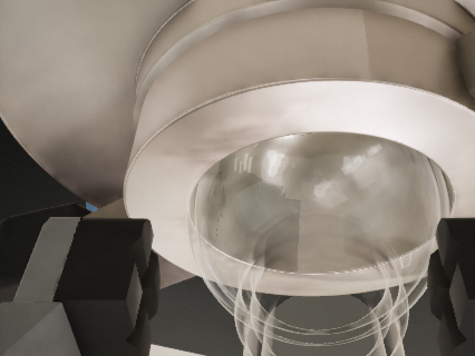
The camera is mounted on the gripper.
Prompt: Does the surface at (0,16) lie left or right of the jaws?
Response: left

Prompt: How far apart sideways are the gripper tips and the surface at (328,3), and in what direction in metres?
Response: right by 0.006 meters

